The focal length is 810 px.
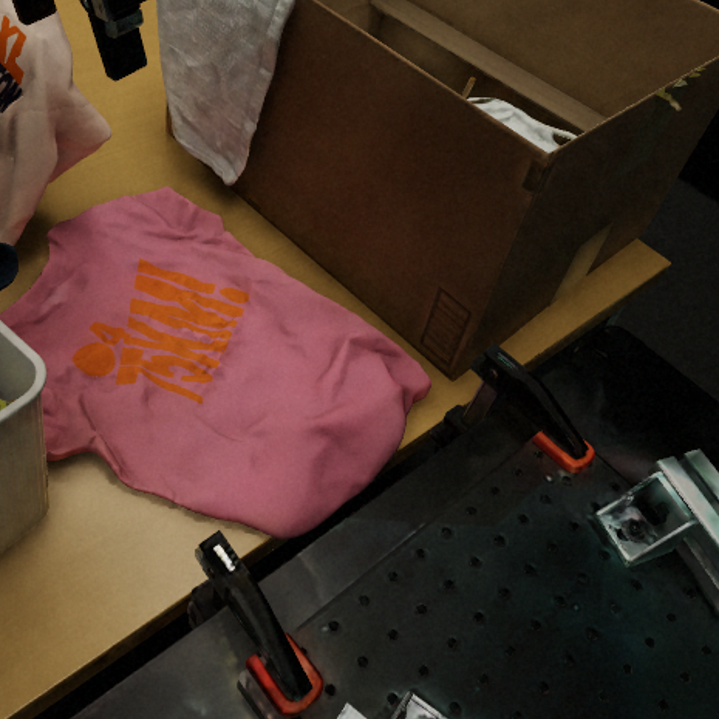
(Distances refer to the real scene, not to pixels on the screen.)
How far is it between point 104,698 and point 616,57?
0.781 metres

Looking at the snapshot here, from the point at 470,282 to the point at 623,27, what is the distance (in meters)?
0.381

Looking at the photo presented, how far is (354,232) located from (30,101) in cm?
31.5

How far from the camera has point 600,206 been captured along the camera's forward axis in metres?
0.760

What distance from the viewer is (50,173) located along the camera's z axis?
69.0 centimetres

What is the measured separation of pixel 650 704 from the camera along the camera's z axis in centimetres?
52.2

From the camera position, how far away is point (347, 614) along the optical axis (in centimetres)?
51.7

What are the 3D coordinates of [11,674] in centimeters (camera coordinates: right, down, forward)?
(-23.0, 20.4, 54.9)

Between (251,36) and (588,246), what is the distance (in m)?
0.387

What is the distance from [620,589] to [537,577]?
0.055 meters

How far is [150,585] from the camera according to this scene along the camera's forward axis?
0.603 metres

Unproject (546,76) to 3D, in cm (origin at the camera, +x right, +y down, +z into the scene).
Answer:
(22.0, -33.8, 94.5)

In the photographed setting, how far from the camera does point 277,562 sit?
144.2cm

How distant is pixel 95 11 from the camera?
34.9 cm

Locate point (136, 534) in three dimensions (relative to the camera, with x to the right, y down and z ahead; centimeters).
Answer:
(-17.0, 12.8, 62.4)

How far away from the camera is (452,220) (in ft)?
2.194

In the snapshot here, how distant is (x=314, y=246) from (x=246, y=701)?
0.461 meters

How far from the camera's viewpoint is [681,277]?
212.0 cm
